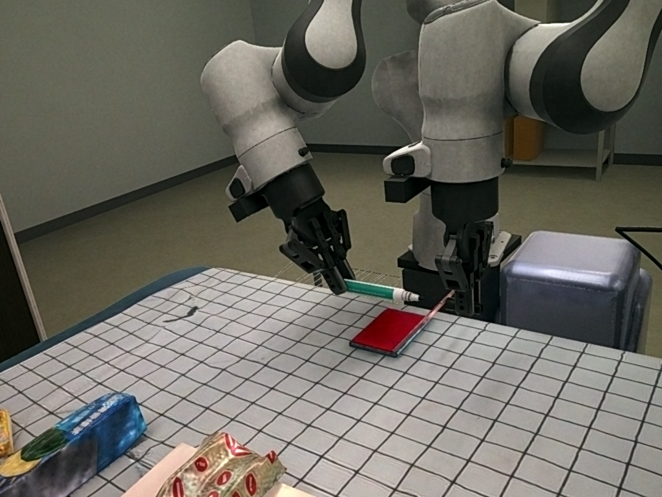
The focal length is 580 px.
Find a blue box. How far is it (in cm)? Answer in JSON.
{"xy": [26, 468], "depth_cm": 62.2}
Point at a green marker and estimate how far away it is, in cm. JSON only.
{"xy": [377, 289], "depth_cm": 75.0}
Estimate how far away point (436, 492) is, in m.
0.594
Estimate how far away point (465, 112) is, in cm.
58.8
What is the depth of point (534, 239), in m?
1.116
